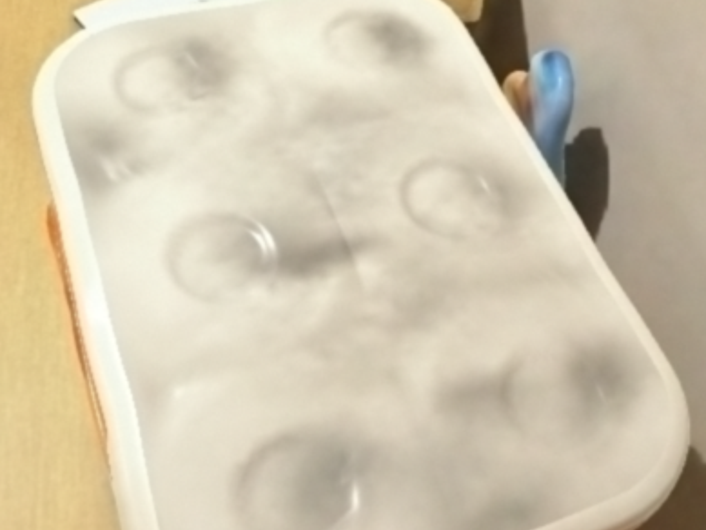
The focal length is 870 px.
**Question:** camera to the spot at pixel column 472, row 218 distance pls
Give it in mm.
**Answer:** Approx. 394 mm.

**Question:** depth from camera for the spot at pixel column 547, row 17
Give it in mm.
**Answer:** Approx. 625 mm.

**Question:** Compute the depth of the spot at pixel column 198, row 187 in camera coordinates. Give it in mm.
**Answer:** Approx. 385 mm.

